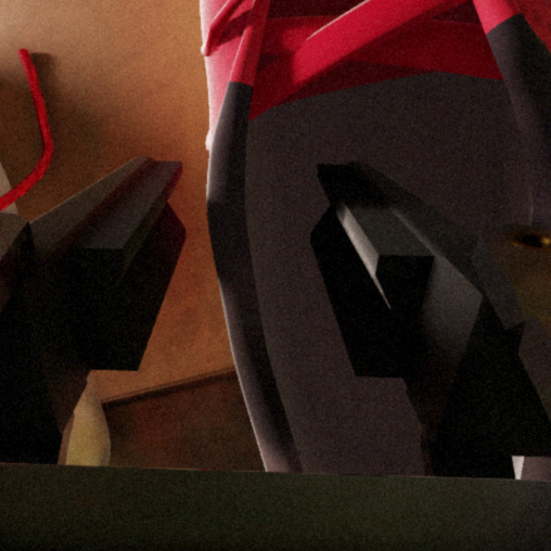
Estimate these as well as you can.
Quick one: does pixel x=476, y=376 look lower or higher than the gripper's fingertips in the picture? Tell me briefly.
Pixel x=476, y=376 is lower in the picture.
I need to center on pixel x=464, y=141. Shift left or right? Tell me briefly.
Pixel x=464, y=141 is positioned to the gripper's right.
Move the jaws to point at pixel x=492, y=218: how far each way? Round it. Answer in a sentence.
For the TCP to aim directly at pixel x=492, y=218, the required in-plane correction is 3 inches to the right and 0 inches down.
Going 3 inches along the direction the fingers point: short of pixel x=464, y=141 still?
Nope
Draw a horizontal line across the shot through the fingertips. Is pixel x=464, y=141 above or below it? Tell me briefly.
Pixel x=464, y=141 appears above the fingertips in the shot.
